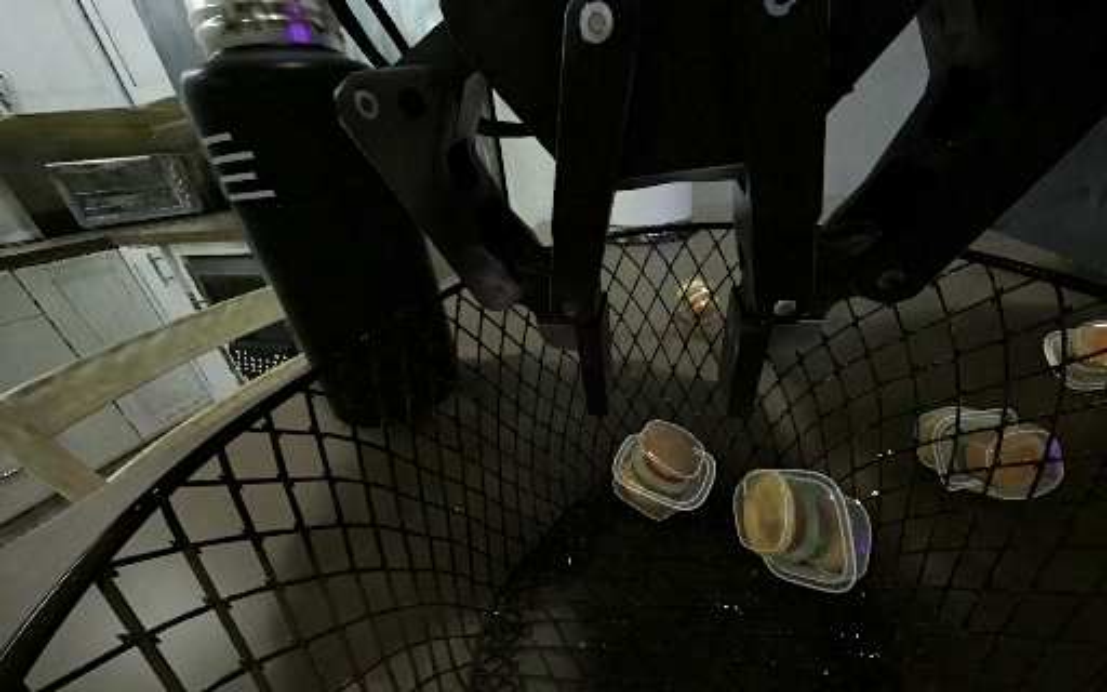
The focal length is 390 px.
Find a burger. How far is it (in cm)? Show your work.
Pixel: (671, 466)
Edges: (623, 445), (704, 497)
Apparent span = √((704 - 623)² + (497 - 445)²) = 96 px
Real span ≈ 3.8 cm
Distance = focal length × real span / apparent span = 390 × 3.8 / 96 = 15.4 cm
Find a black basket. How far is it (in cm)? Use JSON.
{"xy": [55, 597], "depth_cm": 4.2}
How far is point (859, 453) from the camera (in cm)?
18.6
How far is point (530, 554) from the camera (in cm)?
15.5
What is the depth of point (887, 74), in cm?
103.3
